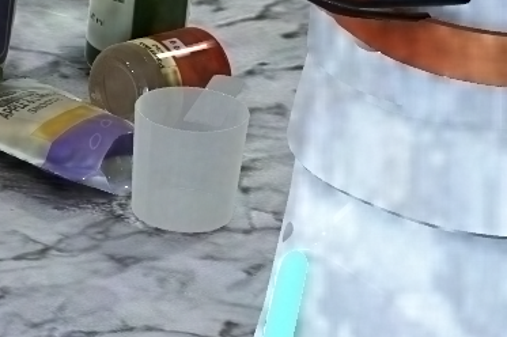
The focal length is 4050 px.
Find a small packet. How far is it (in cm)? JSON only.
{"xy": [40, 117], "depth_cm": 181.8}
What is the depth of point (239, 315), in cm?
170.9
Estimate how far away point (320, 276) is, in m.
1.324
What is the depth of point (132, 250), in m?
1.759
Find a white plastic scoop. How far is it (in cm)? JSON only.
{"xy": [169, 170], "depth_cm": 176.5}
